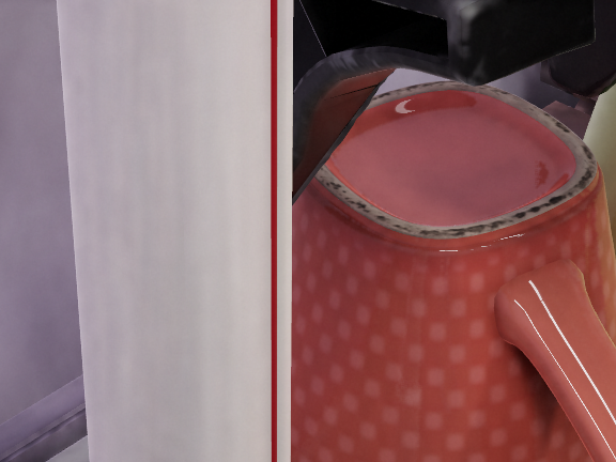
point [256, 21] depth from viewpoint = 202 millimetres
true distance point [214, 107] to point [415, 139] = 167 millimetres
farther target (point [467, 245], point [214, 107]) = point [467, 245]
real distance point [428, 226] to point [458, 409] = 34 millimetres
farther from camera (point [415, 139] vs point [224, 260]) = point [415, 139]
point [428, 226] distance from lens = 340 millimetres
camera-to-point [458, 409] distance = 349 millimetres
